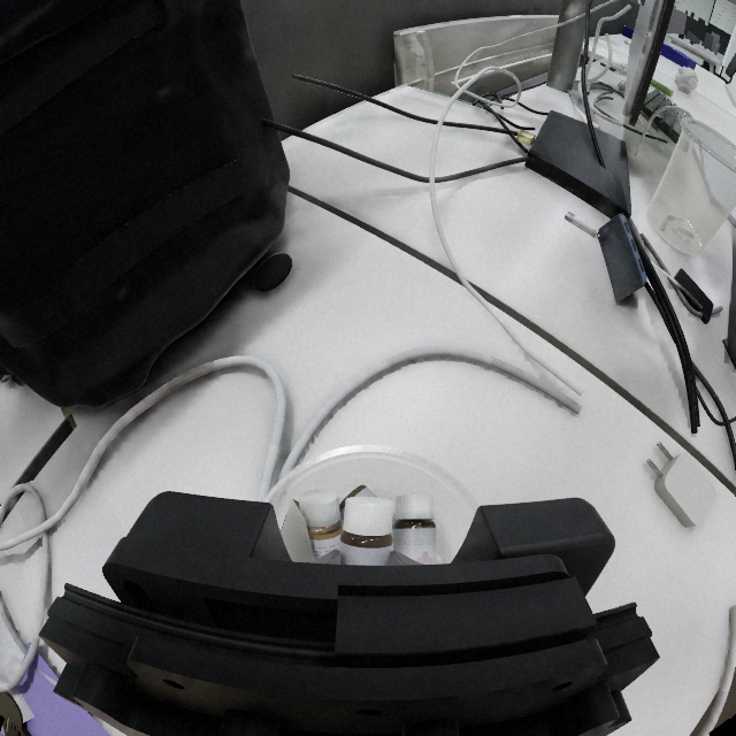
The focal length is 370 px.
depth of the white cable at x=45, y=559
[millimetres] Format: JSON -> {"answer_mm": 204}
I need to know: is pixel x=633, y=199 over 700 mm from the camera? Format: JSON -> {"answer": false}
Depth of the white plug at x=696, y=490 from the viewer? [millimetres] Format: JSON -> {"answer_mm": 195}
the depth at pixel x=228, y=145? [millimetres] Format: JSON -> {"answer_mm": 244}
